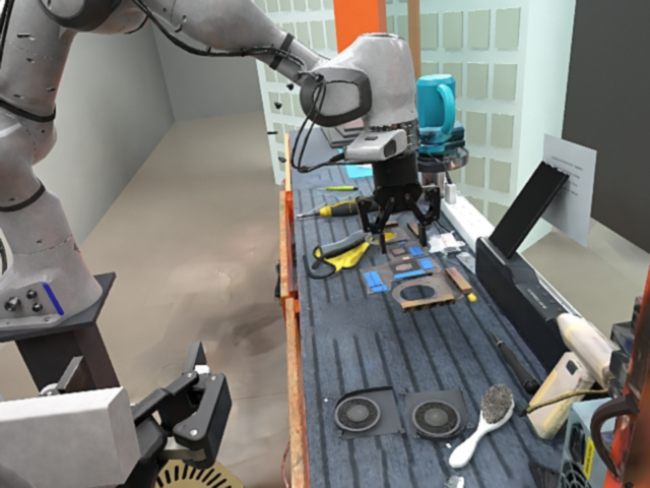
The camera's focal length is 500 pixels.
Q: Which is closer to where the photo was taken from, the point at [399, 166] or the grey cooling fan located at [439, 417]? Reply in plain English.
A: The grey cooling fan located at [439, 417].
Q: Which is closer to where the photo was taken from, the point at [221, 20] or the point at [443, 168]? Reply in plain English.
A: The point at [221, 20].
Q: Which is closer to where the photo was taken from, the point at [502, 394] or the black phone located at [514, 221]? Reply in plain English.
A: The point at [502, 394].
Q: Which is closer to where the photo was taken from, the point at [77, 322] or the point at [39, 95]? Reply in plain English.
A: The point at [39, 95].
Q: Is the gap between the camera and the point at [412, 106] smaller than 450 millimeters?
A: No.
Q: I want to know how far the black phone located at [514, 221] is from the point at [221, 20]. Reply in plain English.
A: Best guess: 566 millimeters.
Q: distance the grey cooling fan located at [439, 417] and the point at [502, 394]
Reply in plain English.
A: Just about 92 millimeters.
